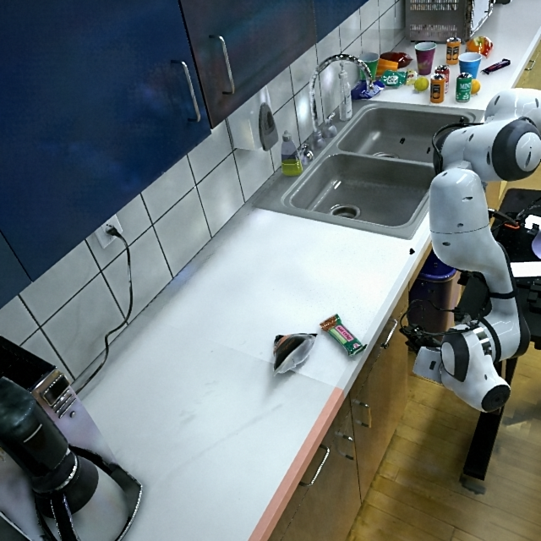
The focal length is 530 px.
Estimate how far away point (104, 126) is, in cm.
77.8
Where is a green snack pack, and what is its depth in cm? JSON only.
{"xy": [343, 335], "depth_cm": 128.9}
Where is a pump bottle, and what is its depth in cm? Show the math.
Location: (347, 112)
Opposite edges: (344, 62), (345, 120)
Size in pixels = √((345 - 344)² + (120 - 62)²) = 58 px
Real size ≈ 22.3 cm
Distance from the camera = focal length · real size / size in pixels = 530 · 22.3 / 58 = 203.8 cm
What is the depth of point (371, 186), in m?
1.981
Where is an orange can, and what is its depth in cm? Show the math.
Location: (440, 81)
Opposite edges: (436, 103), (438, 73)
Size in pixels = √((438 - 436)² + (103 - 73)²) = 30 px
Real size ≈ 11.4 cm
Distance from the camera = focal length · real size / size in pixels = 530 · 11.4 / 30 = 201.4 cm
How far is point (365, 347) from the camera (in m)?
1.267
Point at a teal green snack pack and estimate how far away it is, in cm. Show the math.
Location: (390, 79)
Opposite edges: (381, 77), (405, 79)
Size in pixels = √((405 - 381)² + (79 - 77)²) = 24 px
Real size ≈ 10.7 cm
Distance from the camera = focal length · real size / size in pixels = 530 · 10.7 / 24 = 236.3 cm
